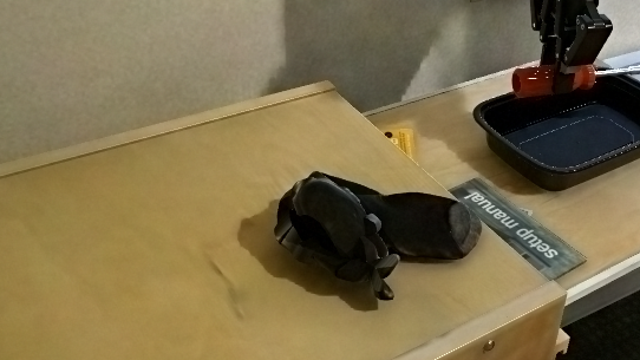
Measured from the camera, the spot at <220, 274> is 25.7 inches away.
The spot at <555, 98> is at a depth of 35.2 inches.
Measured from the camera, the spot at <314, 299> is 24.7 inches away.
From the viewpoint of this photo, the spot at <367, 57> is 40.0 inches away.
The z-distance from the camera to the spot at <539, 93> is 31.0 inches.
